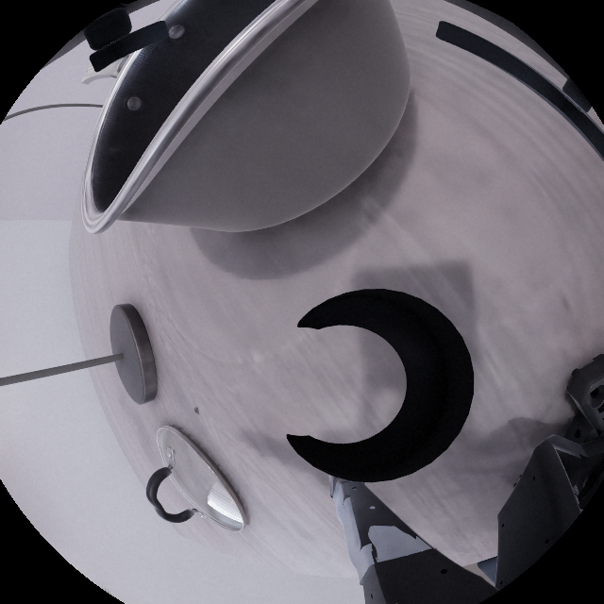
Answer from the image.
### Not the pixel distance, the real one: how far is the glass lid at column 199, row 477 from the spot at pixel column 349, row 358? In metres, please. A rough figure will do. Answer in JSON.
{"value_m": 0.19}

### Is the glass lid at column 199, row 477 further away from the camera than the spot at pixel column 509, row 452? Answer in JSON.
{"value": true}

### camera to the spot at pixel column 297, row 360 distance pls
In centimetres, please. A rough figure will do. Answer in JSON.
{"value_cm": 12}

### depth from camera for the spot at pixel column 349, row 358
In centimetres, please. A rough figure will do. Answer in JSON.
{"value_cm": 10}

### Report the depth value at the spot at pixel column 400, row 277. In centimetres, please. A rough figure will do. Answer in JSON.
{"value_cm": 9}

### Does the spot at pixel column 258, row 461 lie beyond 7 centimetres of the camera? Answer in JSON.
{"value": true}

